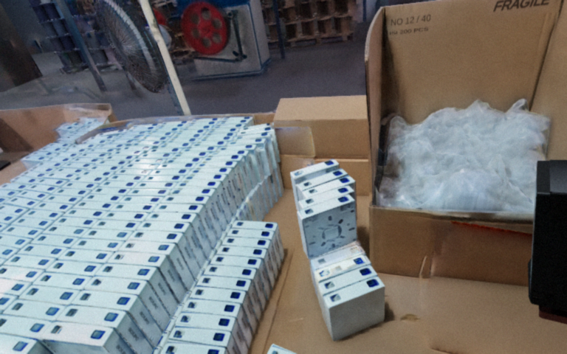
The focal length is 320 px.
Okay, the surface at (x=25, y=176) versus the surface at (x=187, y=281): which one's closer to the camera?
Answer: The surface at (x=187, y=281).
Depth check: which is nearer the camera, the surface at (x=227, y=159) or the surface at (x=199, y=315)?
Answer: The surface at (x=199, y=315).
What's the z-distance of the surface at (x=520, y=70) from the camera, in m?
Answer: ~0.581 m.
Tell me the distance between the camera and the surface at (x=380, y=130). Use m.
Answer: ~0.687 m.
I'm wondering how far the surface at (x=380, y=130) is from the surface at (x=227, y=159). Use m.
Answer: ~0.333 m.
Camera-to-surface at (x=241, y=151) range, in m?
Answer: ~0.651 m.
